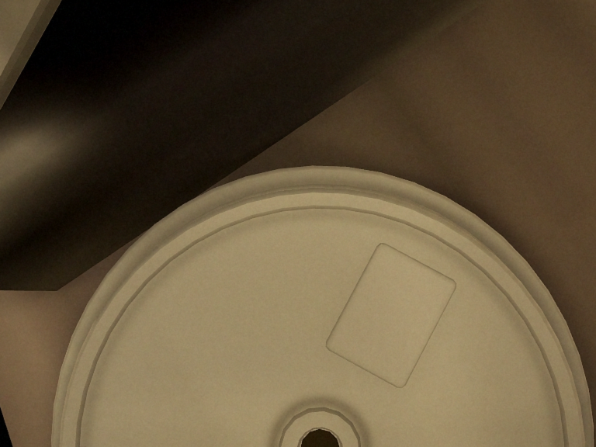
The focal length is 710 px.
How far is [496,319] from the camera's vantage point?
0.110 meters

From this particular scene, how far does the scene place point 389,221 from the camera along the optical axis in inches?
4.43

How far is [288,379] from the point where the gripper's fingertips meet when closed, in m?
0.009

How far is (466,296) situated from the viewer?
0.364 ft

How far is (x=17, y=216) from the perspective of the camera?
0.291 ft

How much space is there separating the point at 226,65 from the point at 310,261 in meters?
0.038

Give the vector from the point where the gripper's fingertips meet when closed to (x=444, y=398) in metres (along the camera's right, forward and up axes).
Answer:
(0.018, 0.001, 0.004)

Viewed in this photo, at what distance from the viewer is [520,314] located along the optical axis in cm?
11.0

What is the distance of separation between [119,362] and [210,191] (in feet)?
0.110

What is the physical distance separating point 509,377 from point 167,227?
0.062 metres

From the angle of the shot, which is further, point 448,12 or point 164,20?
point 448,12

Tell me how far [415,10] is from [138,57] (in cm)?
6.0

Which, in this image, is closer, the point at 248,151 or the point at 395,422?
the point at 395,422

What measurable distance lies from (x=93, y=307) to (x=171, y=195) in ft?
0.078

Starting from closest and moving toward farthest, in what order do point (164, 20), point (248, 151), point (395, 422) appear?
point (164, 20) < point (395, 422) < point (248, 151)

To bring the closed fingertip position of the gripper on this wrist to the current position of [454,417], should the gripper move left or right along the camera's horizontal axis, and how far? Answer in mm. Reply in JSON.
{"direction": "right", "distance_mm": 20}

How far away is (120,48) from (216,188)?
6.1 cm

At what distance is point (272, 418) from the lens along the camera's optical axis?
110 millimetres

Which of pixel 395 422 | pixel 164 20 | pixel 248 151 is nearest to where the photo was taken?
pixel 164 20

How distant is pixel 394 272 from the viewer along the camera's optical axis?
0.363 ft

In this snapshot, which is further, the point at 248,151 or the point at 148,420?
the point at 248,151

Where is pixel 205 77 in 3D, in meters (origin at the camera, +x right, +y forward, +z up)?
(-0.011, 0.085, 0.018)

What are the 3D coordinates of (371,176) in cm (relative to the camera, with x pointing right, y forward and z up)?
(1.3, 12.5, 0.8)

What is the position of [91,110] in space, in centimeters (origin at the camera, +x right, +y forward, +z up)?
(-2.2, 7.4, 1.2)

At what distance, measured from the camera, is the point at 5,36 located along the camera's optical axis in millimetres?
141

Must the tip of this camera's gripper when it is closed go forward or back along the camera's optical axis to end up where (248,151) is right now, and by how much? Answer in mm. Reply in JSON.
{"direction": "forward", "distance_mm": 22}

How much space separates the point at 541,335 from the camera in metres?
0.109
